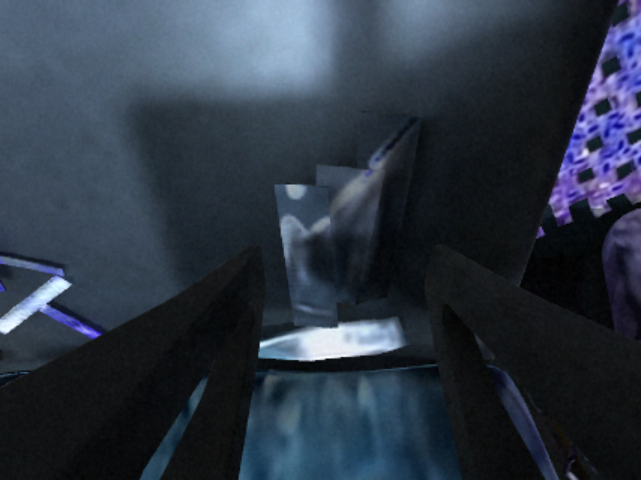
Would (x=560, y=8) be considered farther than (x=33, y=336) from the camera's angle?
No

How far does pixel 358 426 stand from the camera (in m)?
0.122

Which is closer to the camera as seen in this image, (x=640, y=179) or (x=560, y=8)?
(x=560, y=8)

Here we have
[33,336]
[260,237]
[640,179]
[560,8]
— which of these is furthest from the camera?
[640,179]

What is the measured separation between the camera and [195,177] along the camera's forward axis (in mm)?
94

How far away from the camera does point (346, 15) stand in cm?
7.3

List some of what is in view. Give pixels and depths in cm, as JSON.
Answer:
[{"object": "blue-grey strip", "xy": [314, 248], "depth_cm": 10.1}]

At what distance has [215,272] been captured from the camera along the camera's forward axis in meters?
0.069

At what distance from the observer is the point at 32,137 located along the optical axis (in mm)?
89

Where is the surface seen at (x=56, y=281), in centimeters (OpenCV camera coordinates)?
(-8.1, 1.3, 11.3)

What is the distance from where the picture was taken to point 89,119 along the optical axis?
0.086 meters

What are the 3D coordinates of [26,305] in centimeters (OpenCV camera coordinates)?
(-9.5, 2.1, 12.0)

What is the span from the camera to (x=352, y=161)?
9.1cm

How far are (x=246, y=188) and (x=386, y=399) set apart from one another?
9.0 cm

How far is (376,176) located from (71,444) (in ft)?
0.241

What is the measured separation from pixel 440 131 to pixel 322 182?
0.031 meters

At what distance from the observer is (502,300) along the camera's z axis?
0.055m

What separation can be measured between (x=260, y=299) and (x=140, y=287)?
0.051 m
